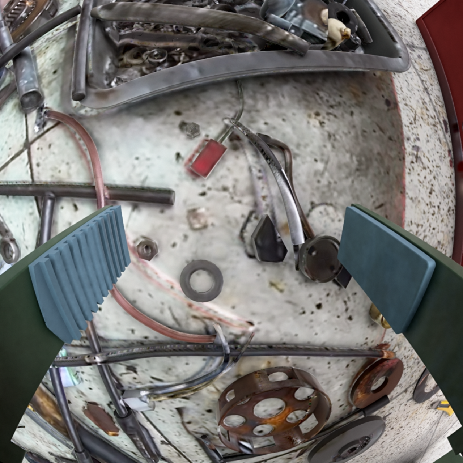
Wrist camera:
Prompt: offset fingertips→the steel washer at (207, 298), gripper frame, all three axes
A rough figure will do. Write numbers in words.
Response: two centimetres left; seven centimetres down; five centimetres forward

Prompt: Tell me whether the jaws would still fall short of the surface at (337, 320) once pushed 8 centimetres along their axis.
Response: no

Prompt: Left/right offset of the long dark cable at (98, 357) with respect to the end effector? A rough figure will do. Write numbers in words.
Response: ten centimetres left

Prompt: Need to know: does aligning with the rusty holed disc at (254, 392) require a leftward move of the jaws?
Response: no

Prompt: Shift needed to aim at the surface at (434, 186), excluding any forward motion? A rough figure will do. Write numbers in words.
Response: twenty centimetres right; one centimetre up

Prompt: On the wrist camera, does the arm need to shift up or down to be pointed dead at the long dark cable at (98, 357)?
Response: down

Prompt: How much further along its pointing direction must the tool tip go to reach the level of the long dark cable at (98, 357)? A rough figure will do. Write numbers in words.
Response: one centimetre

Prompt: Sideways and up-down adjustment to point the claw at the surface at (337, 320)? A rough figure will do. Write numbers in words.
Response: nine centimetres right; ten centimetres down

